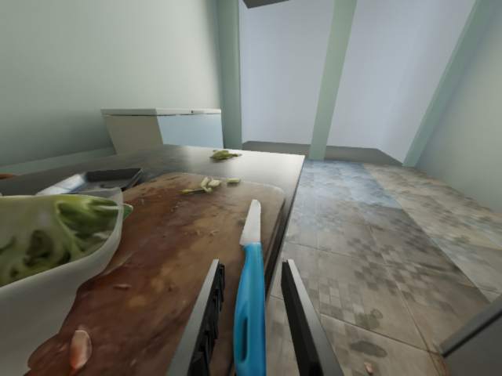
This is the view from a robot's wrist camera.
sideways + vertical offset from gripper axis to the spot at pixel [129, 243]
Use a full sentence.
To center the spot at pixel [129, 243] on the tool axis, the gripper moves 13.6 cm left and 2.7 cm down.
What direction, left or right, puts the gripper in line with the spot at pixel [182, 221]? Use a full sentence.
In the photo, the spot at pixel [182, 221] is found to the left of the gripper.
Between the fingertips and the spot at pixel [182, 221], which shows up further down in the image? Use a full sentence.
The fingertips are further down in the image.
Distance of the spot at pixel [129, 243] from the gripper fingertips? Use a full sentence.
The gap between the jaw tips and the spot at pixel [129, 243] is about 15.5 cm.
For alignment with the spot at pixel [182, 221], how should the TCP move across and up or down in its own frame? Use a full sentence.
In the gripper's frame, pointing the fingers straight at the spot at pixel [182, 221] calls for a shift of 9.3 cm left and 2.0 cm down.
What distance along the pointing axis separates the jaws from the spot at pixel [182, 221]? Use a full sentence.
Along the gripper's pointing direction, the spot at pixel [182, 221] lies ahead of the fingertips by 10.8 cm.
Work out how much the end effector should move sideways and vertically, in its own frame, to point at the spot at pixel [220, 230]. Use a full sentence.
To line the gripper up with the spot at pixel [220, 230] in its own frame, it should move 3.8 cm left and 2.3 cm down.
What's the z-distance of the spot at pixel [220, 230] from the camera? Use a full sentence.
The z-distance from the camera to the spot at pixel [220, 230] is 19.2 cm.
